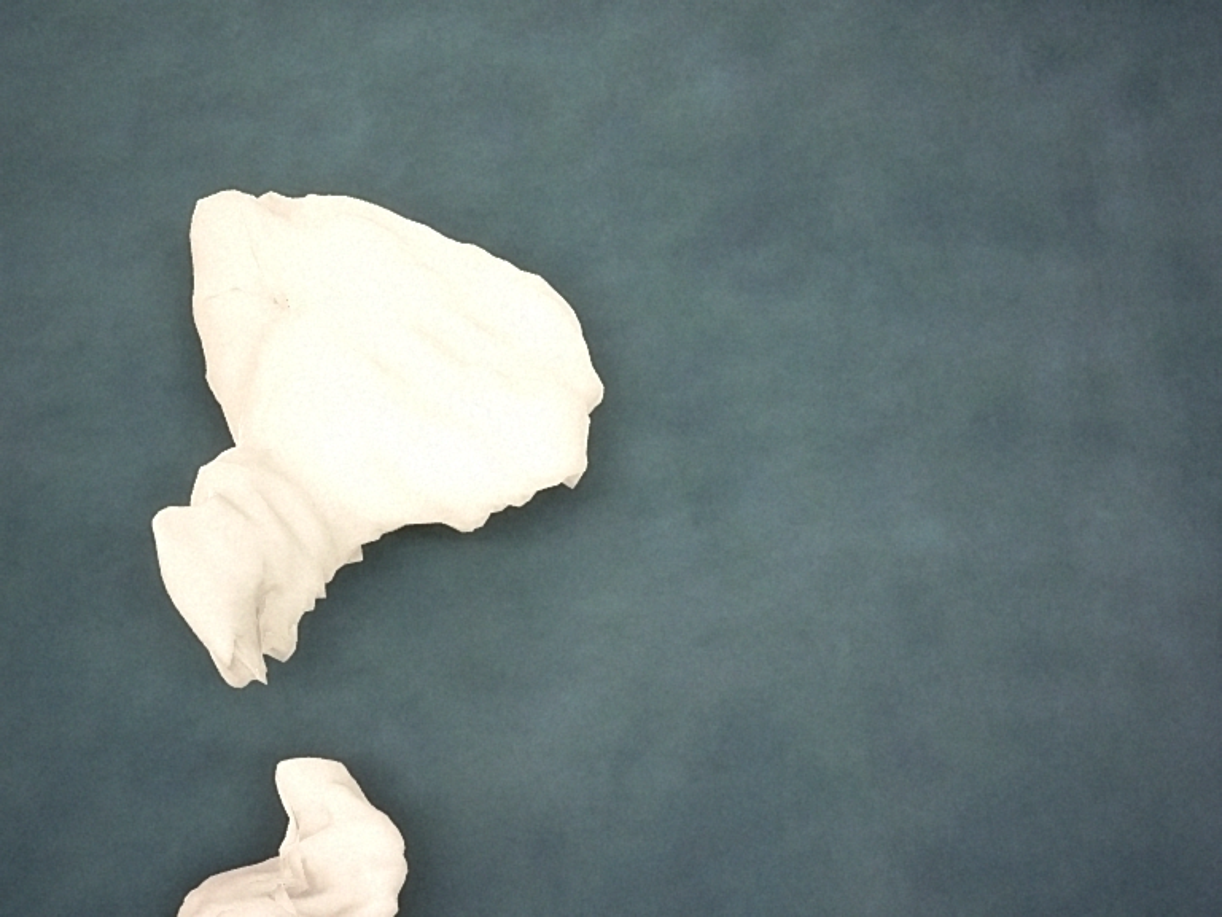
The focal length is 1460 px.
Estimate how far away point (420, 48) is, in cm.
29.6
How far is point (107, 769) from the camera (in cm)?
22.8
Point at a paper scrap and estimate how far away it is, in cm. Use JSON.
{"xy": [341, 441], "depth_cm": 22.4}
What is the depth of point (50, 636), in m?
0.236
